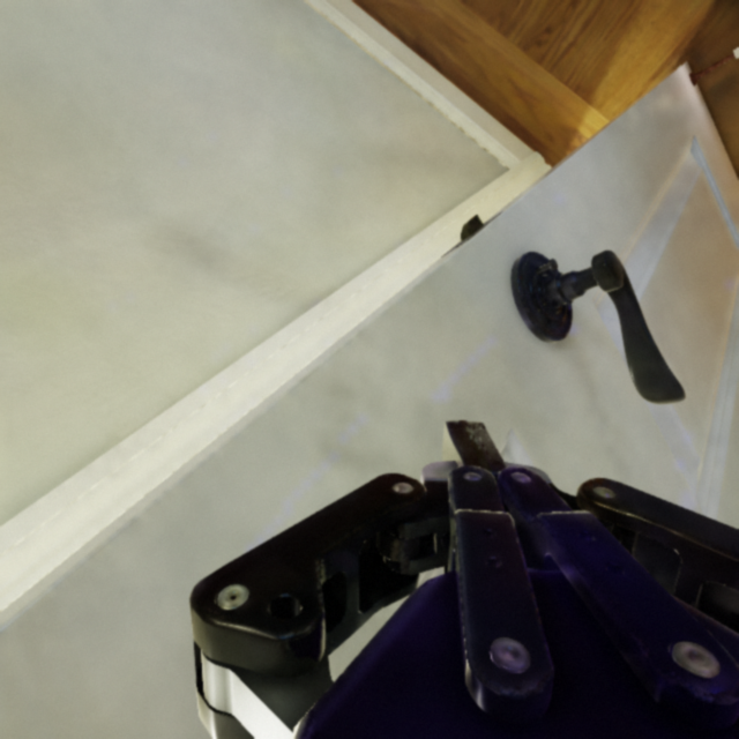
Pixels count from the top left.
Of pixel (96, 493) and pixel (587, 417), the one farther from the camera is pixel (96, 493).
The scene depth at pixel (455, 84) is 45.6 inches.
Measured from the camera, pixel (610, 91) is 39.1 inches away.
Along the camera's viewing axis, pixel (13, 303) is 19.1 inches out.
